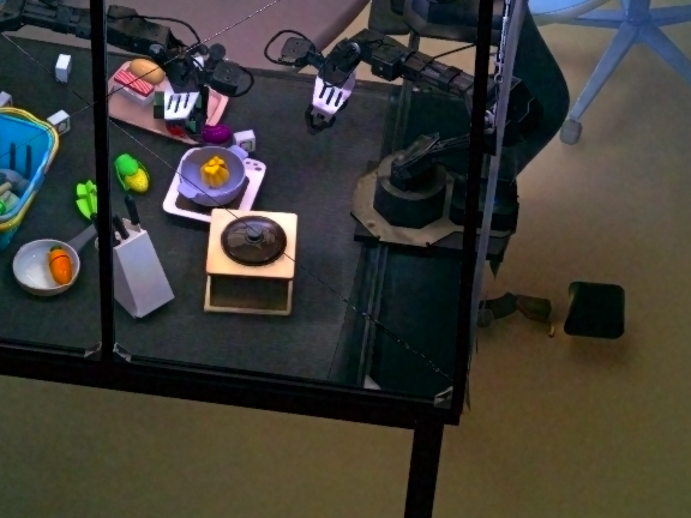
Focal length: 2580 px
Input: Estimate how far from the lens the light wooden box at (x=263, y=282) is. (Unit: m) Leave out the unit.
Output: 4.44
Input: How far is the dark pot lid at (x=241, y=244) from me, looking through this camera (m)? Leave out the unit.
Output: 4.45
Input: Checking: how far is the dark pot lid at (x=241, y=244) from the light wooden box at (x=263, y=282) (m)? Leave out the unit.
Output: 0.08
